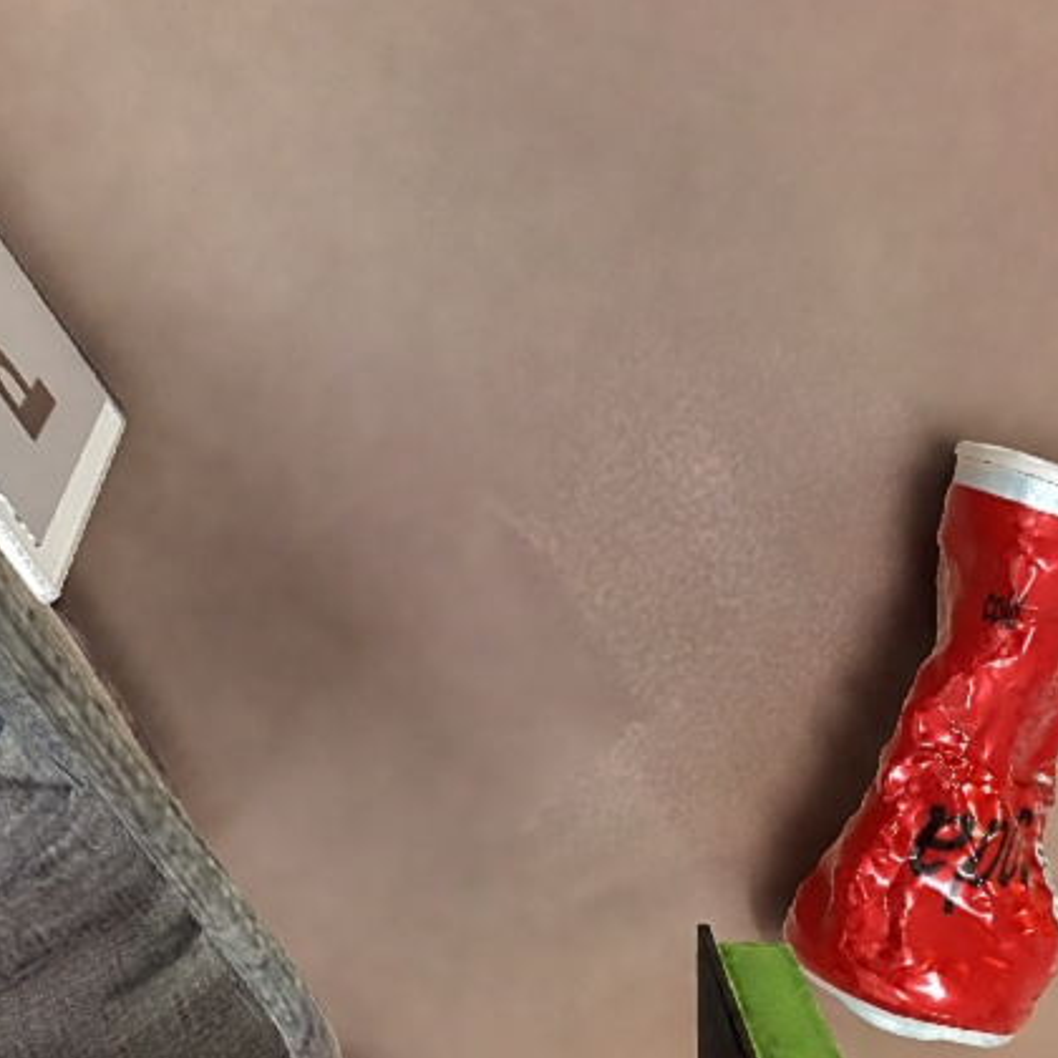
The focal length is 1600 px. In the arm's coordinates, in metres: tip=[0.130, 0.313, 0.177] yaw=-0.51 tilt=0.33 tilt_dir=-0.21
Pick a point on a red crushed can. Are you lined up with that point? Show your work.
Red crushed can: pixel (1044, 618)
Where the gripper would land: (72, 595)
Offset right in the image: about 0.190 m
Offset up in the image: about -0.023 m
Image right, in the arm's axes = (cos(yaw), sin(yaw)) = (cos(-0.51), sin(-0.51)) = (0.873, -0.488)
Image up, in the arm's axes = (-sin(yaw), cos(yaw)) = (0.488, 0.873)
Move = offset right * image right + offset up * image up = 0.190 * (0.873, -0.488) + (-0.023) * (0.488, 0.873) = (0.155, -0.113) m
Target = tip + move = (0.130, 0.313) + (0.155, -0.113) = (0.285, 0.200) m
Distance to move = sqrt(0.155^2 + (-0.113)^2) = 0.192 m
Lined up (within 0.02 m)? 0.192 >= 0.02, so no
